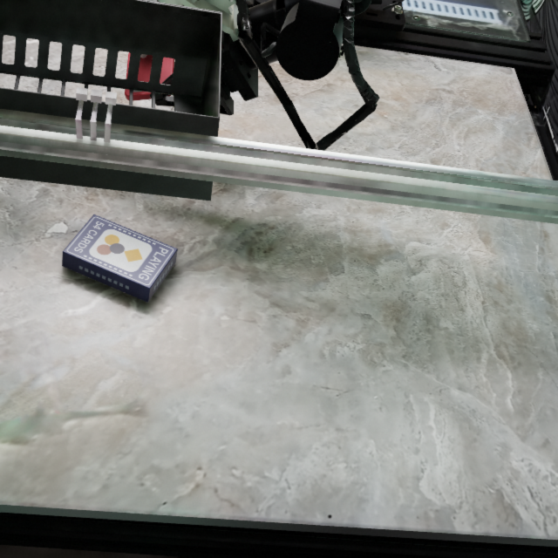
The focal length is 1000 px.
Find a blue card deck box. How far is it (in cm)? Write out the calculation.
Position in the image: (111, 248)
Opposite edges: (73, 238), (165, 276)
Apparent span = sqrt((165 - 73)^2 + (276 - 238)^2) = 100 px
Physical span ≈ 9.3 cm
Distance = focal length * physical span / apparent span = 1000 * 9.3 / 100 = 93.0 cm
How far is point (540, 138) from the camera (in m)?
1.333
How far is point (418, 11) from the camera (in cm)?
137.8
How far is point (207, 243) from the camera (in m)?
0.998
